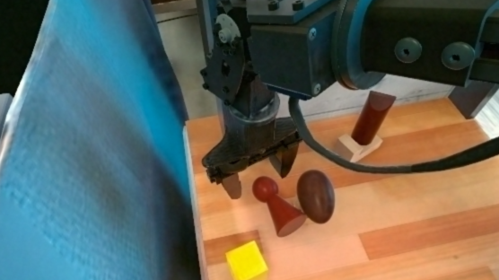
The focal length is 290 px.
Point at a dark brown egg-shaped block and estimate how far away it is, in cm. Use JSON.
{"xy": [310, 194], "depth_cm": 30.5}
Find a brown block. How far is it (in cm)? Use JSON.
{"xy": [369, 130], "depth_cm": 34.9}
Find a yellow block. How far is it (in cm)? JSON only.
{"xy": [250, 270], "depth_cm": 25.6}
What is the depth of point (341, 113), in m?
0.418
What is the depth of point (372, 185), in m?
0.362
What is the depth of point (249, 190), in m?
0.365
